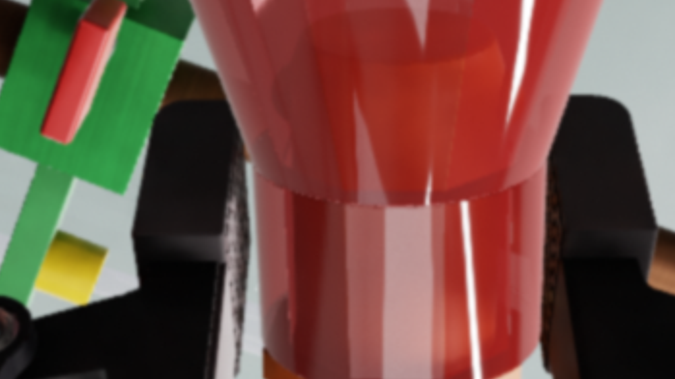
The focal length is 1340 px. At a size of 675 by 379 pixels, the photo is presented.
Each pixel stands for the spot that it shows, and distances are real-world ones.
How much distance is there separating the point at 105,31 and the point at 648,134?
2.040ft

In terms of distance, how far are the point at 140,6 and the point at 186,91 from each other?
1.9 centimetres

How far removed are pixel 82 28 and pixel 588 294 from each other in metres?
0.144

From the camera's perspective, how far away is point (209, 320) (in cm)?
10.7

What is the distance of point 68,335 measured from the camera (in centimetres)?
10.6

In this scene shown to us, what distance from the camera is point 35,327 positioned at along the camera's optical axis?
107 millimetres

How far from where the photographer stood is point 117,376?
0.338 feet

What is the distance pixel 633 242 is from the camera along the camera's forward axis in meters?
0.111

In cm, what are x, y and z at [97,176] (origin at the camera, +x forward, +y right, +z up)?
(27.2, -4.8, 0.3)

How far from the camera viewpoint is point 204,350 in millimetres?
105

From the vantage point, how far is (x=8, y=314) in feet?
0.342

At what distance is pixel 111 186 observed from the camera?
0.894 ft

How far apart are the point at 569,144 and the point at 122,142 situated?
0.163m

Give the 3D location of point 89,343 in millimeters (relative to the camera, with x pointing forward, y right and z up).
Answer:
(106, -19, -12)
